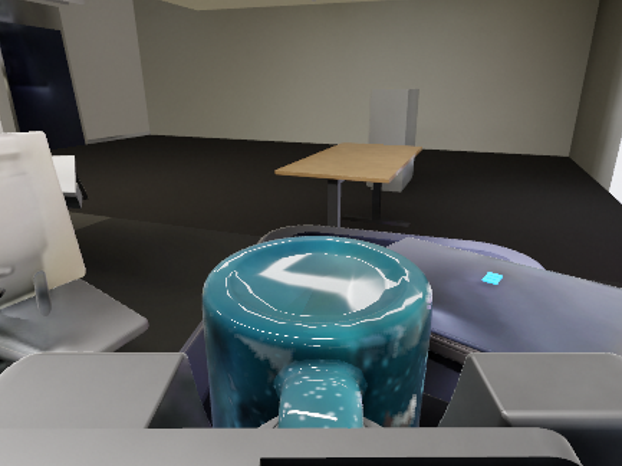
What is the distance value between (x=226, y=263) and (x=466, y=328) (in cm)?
27.3

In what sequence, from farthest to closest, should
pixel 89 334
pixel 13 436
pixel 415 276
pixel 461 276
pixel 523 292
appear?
pixel 89 334
pixel 461 276
pixel 523 292
pixel 415 276
pixel 13 436

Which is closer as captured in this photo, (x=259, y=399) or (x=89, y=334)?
(x=259, y=399)

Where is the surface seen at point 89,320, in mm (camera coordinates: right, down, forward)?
(-762, 304, 1511)

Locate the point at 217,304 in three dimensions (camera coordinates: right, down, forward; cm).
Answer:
(-3.4, 2.7, 16.1)

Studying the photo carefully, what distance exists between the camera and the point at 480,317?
405 millimetres

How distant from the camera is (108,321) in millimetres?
1500

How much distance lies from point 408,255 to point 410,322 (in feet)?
1.374

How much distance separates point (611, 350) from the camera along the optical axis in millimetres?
348

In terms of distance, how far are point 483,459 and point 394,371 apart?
0.392 feet

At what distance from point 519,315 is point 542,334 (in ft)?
0.111

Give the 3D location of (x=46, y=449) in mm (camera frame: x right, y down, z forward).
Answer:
(-23, 19, 37)

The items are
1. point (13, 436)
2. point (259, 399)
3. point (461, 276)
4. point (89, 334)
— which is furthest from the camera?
point (89, 334)

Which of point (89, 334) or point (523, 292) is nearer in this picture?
point (523, 292)

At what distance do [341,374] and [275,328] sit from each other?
0.027 meters

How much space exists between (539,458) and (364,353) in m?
0.108

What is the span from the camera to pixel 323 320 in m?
0.155

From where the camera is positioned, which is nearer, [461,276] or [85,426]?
[85,426]

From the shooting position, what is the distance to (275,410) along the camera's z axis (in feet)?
0.497

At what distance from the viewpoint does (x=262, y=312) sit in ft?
0.510

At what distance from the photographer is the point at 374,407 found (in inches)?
5.97

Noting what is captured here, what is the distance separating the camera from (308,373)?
0.449 feet

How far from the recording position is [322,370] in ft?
0.456
